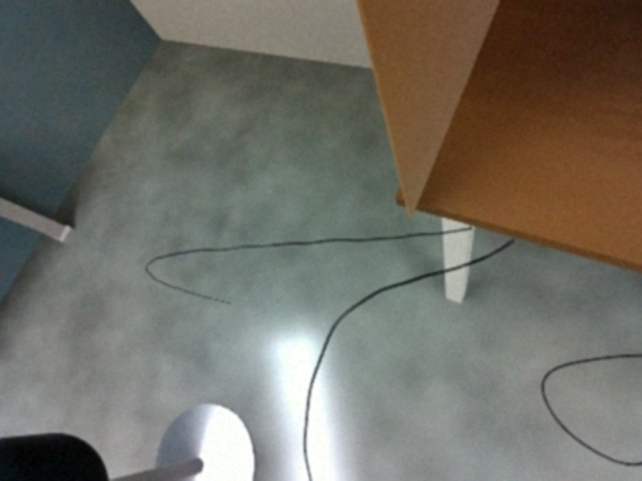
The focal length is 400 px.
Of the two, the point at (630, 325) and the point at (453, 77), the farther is the point at (630, 325).
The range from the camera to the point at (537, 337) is 1092 millimeters.
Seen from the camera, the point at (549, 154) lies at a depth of 507 millimeters.
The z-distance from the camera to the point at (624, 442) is 965 millimeters.
